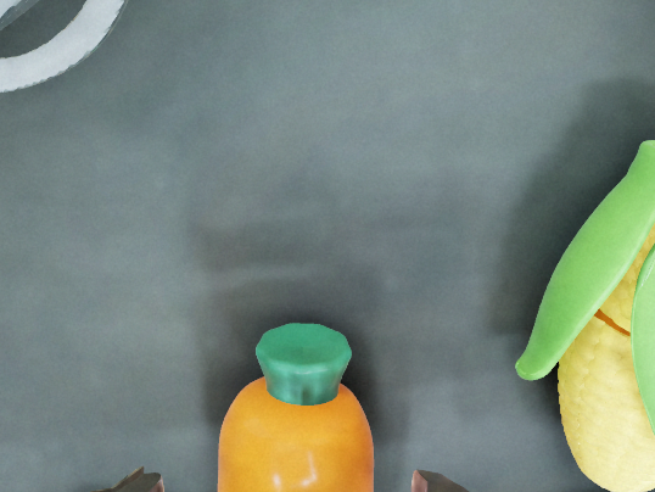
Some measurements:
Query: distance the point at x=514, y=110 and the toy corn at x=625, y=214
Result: The actual distance between the point at x=514, y=110 and the toy corn at x=625, y=214 is close to 3.6 cm.
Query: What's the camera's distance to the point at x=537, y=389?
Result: The picture puts the point at x=537, y=389 at a depth of 19.7 cm.
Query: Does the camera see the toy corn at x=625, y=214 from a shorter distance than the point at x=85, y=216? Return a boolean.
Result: true
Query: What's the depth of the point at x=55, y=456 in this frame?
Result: The point at x=55, y=456 lies at roughly 19.8 cm from the camera.
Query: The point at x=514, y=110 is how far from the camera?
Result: The camera is separated from the point at x=514, y=110 by 17.7 cm.
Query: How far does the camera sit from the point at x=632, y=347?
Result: The distance between the lens and the point at x=632, y=347 is 15.3 cm.
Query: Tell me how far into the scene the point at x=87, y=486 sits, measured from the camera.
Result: In camera coordinates, the point at x=87, y=486 has a depth of 20.1 cm.
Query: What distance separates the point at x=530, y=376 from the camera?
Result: The estimated depth of the point at x=530, y=376 from the camera is 17.3 cm.
